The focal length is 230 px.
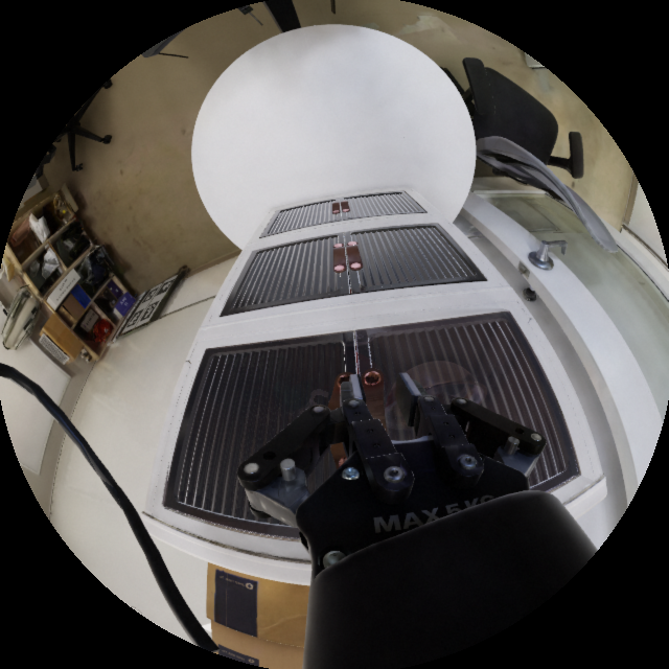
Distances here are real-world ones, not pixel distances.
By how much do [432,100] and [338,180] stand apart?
0.399 meters

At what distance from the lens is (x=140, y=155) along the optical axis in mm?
848

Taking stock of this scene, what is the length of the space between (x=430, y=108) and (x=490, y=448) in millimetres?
799

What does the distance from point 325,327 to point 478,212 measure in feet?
3.053

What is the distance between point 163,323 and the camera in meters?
1.169

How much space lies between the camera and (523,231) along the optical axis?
0.610m

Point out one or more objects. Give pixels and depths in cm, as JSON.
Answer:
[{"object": "office chair", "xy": [499, 125], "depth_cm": 52.5}, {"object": "cabinet tier", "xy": [451, 257], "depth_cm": 32.9}]

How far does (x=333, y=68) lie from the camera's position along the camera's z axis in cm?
33.2

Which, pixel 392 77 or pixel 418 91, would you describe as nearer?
pixel 392 77

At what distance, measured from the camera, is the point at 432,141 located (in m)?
0.490

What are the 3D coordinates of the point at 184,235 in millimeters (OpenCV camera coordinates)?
(-1112, -732, 1387)

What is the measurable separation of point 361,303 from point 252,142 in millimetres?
629

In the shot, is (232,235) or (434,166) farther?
(232,235)

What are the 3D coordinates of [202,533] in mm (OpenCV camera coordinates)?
(-115, 173, 128)

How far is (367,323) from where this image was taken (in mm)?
258

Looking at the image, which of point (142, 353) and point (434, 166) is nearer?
point (434, 166)

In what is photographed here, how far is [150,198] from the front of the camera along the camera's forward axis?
1.107 metres

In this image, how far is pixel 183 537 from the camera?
0.397ft
